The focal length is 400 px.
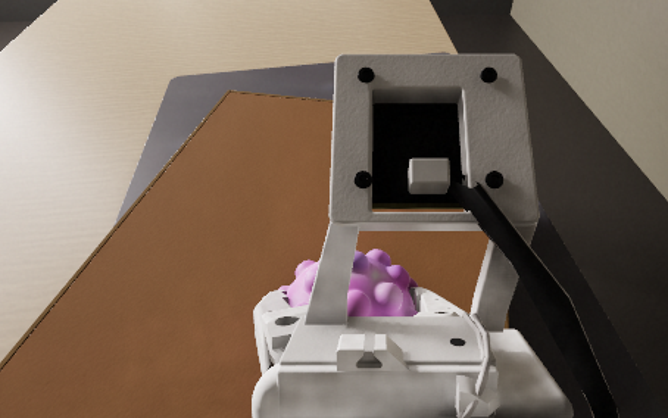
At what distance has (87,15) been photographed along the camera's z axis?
78.8cm

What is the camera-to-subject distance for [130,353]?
0.671 feet

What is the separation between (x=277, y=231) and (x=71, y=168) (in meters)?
0.335

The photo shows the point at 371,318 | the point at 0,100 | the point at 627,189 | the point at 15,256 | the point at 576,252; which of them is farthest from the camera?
the point at 627,189

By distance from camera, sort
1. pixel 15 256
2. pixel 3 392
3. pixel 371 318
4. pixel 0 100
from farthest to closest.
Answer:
1. pixel 0 100
2. pixel 15 256
3. pixel 3 392
4. pixel 371 318

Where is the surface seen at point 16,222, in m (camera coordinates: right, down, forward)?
(-0.295, 0.015, 0.419)

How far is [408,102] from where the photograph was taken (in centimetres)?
10.1

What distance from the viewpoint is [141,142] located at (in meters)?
0.495

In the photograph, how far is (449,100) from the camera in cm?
9.9

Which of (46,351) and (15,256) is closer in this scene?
(46,351)

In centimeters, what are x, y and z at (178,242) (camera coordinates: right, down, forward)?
(-9.0, 2.1, 25.2)

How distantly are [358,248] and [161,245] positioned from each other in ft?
0.388

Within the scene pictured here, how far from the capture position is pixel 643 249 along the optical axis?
3.755ft

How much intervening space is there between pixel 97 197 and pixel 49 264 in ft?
0.268

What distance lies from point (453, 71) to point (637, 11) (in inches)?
71.14

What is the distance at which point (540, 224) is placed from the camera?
34.0cm

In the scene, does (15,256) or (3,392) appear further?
(15,256)

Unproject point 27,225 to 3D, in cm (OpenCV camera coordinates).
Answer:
(-28.3, 1.8, 41.5)

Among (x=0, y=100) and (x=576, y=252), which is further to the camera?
(x=576, y=252)

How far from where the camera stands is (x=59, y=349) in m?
0.211

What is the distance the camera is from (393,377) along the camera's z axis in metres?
0.074

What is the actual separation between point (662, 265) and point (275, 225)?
1.358m

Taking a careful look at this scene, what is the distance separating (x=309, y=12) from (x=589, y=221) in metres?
1.115
